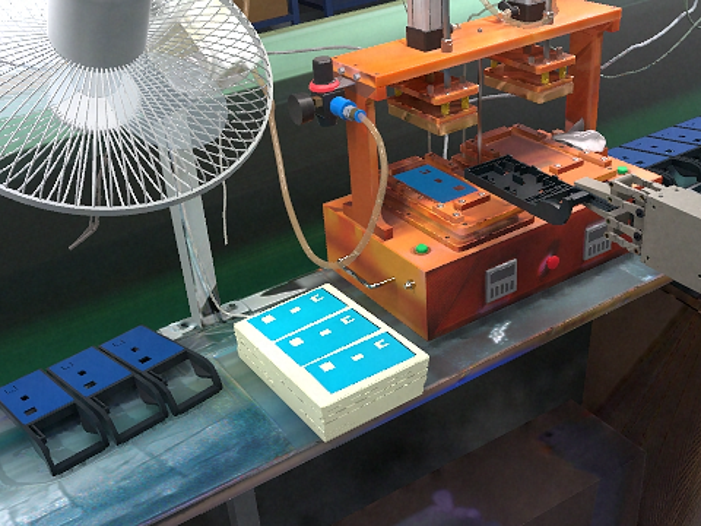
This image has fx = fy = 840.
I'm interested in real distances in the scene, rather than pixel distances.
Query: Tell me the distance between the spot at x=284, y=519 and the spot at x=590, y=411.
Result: ~0.71 metres
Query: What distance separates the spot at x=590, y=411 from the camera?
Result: ~1.82 metres
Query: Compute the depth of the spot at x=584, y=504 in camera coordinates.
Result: ~1.62 metres
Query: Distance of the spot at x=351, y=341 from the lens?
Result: ~1.09 metres
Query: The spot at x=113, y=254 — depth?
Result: ~1.46 metres
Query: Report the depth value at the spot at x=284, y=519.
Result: ~1.86 metres
